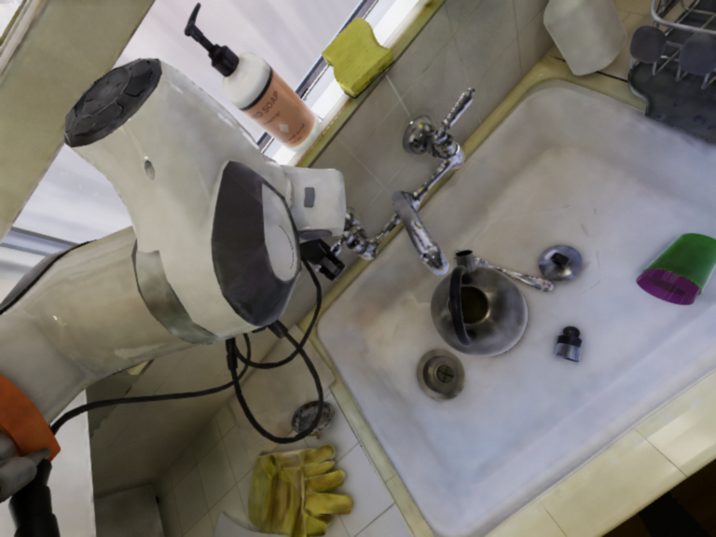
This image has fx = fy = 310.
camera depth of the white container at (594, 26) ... 18 inches
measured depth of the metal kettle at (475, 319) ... 28 inches
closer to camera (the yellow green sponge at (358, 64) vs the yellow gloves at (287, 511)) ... the yellow green sponge
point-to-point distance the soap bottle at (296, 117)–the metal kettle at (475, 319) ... 22 inches
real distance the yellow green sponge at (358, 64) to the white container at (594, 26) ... 14 inches
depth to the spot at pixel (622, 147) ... 22 inches
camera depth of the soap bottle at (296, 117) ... 17 inches
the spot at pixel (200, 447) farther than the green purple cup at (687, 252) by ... 12 inches
